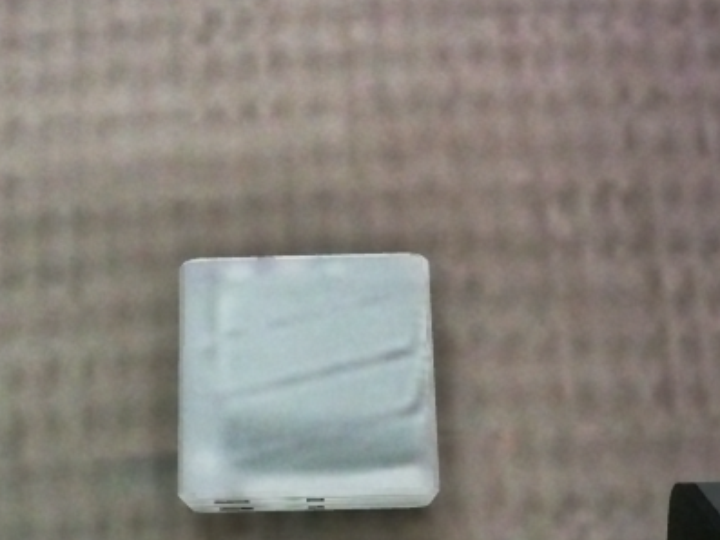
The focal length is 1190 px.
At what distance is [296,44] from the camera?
288 millimetres

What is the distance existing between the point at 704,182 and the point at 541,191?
0.123ft

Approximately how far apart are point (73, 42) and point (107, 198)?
0.041 metres

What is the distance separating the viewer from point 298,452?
0.231 metres

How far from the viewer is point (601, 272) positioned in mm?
273

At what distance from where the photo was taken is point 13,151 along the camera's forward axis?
27.8 centimetres

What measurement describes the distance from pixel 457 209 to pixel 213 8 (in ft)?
0.254

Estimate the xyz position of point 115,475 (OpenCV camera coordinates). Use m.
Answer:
(-0.054, 0.045, 0.256)

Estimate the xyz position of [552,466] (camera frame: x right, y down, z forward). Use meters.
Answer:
(0.042, 0.043, 0.259)

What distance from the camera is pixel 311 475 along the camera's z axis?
0.755 ft

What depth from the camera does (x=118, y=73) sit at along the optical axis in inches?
11.22

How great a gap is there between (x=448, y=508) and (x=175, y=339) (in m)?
0.071

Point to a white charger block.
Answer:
(265, 405)

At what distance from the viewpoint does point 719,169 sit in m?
0.281

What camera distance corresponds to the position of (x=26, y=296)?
0.878 feet
